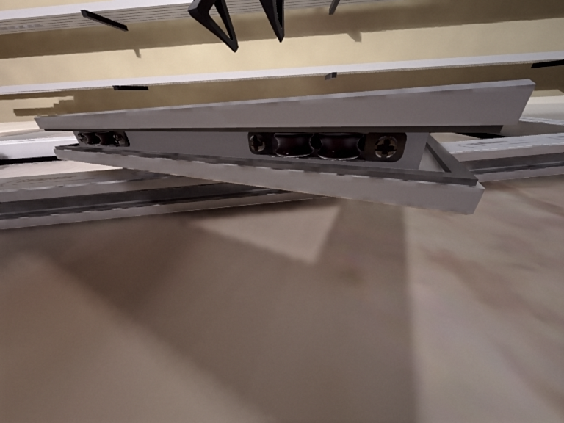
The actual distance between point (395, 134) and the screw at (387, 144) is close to 0.3 centimeters.
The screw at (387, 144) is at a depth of 6.2 centimeters.
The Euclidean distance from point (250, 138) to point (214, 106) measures 1.8 centimeters.
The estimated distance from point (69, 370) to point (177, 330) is 3.6 centimeters.
